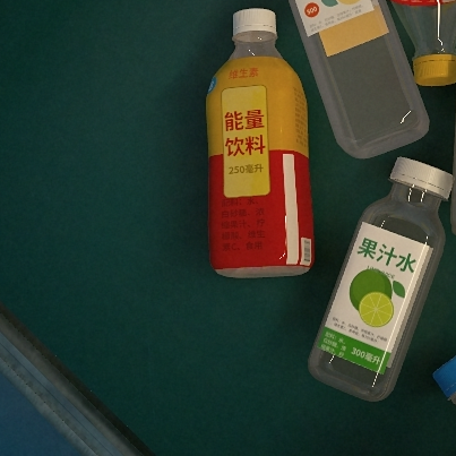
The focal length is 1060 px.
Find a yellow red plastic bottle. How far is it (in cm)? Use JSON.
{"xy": [258, 225], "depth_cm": 68.4}
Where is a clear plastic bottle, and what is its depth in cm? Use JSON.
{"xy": [402, 284], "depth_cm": 66.4}
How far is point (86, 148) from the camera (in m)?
0.802
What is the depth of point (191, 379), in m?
0.749
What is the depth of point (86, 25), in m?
0.819
